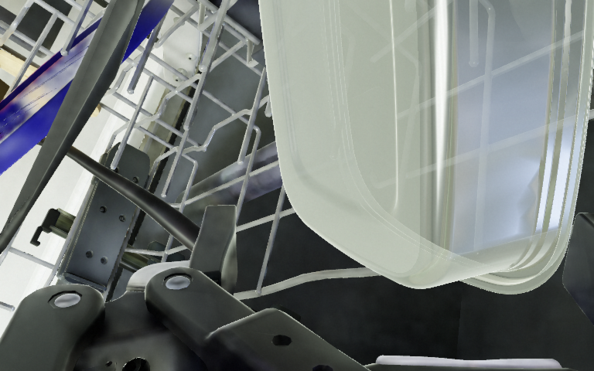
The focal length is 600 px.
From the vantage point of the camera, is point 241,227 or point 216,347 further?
point 241,227

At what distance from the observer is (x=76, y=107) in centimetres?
7.3

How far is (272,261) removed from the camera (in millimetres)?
724

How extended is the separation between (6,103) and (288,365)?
0.365m

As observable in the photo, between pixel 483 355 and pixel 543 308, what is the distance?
0.368ft

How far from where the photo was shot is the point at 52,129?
7.4cm

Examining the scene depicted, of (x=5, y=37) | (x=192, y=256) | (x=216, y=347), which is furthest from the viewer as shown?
(x=5, y=37)

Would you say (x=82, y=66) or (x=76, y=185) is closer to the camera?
(x=82, y=66)

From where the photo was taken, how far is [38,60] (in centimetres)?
68.3

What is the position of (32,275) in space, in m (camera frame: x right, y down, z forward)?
(-0.270, 0.092, 0.618)

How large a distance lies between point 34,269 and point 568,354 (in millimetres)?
666

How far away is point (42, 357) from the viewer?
0.090 meters

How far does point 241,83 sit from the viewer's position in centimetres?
76.2

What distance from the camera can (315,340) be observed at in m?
0.089

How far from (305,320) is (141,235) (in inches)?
9.33

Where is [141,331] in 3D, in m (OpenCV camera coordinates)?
(-0.027, 0.025, 0.106)

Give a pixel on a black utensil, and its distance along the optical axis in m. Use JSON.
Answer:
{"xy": [179, 222], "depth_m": 0.473}

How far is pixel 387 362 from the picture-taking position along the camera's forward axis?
0.096 m
